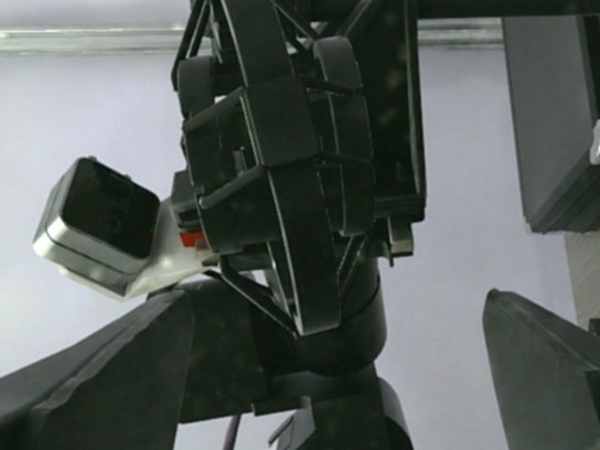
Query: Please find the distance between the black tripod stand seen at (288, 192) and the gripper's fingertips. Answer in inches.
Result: 0.9
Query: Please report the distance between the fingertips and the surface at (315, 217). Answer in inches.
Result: 0.6
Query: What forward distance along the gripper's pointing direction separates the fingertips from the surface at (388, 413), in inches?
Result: 2.7
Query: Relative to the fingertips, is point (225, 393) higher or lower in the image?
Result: lower
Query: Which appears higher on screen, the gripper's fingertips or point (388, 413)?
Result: the gripper's fingertips
